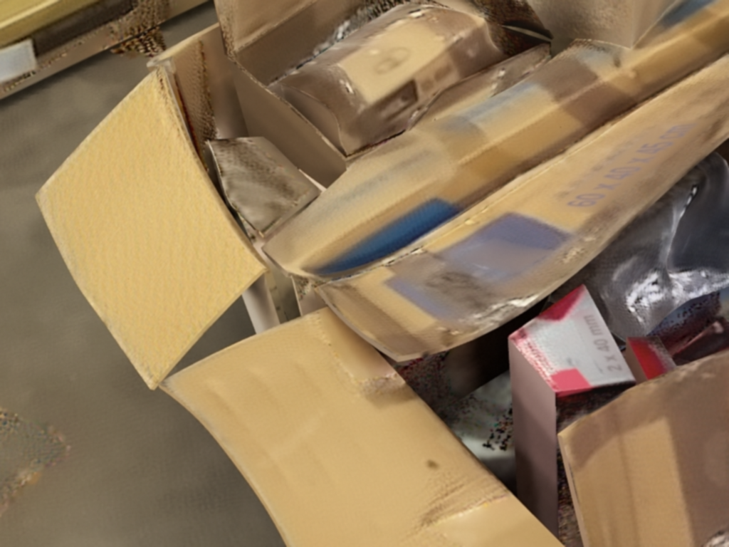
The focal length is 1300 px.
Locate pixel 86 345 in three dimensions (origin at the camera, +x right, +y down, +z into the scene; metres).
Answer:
(-0.397, 0.103, 1.859)

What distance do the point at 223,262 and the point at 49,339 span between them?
681 mm

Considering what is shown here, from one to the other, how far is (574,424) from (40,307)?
3.836 ft

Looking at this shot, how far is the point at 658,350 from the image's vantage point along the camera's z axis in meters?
1.223

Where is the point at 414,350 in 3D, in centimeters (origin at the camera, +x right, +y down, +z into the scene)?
(4.4, 6.7, 112.8)

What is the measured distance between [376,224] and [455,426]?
10.86 inches

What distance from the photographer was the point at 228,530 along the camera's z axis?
163.0 cm

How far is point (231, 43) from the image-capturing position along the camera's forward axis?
1513 millimetres

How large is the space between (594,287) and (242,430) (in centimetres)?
39.3

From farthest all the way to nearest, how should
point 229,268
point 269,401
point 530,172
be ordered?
point 530,172 → point 229,268 → point 269,401

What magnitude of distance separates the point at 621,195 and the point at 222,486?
2.293ft

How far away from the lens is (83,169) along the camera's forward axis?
4.836 ft

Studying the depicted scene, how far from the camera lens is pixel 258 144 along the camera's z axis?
1.556 meters

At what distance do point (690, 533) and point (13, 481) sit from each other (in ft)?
3.307

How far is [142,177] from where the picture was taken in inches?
55.27

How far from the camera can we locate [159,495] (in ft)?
5.499

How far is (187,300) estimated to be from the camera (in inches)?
51.19

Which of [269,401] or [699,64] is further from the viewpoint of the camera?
[699,64]

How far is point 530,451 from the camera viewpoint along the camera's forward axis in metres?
1.264

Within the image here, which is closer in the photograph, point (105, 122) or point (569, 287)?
point (569, 287)

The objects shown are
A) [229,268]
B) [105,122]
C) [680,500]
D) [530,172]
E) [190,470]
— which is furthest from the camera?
[190,470]

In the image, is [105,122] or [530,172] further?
[105,122]

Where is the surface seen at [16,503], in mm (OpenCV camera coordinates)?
(-454, 299, 1695)
